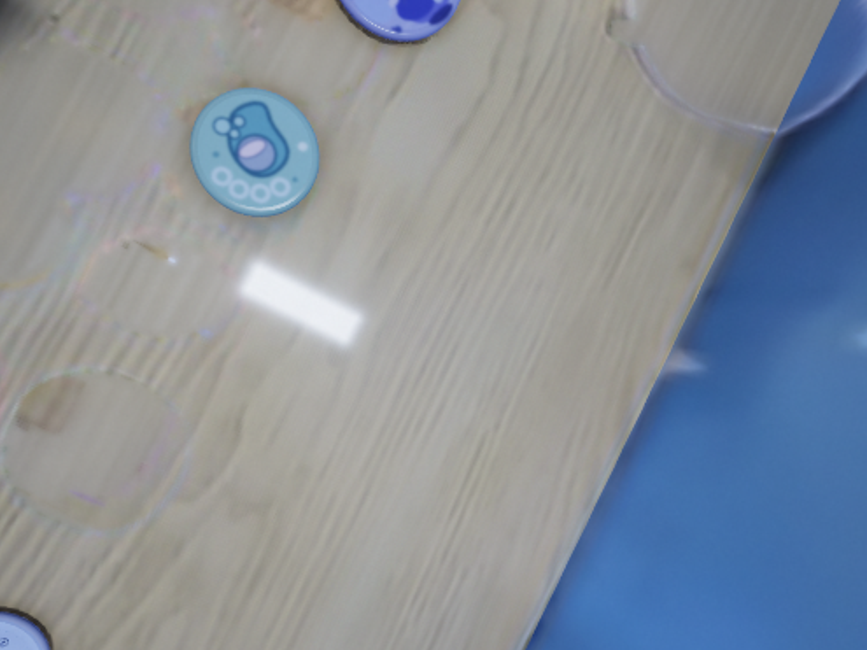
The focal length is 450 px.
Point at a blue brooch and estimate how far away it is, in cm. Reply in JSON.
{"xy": [268, 151], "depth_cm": 18.0}
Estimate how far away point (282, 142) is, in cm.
18.1
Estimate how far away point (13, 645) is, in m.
0.17
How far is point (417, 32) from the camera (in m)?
0.19
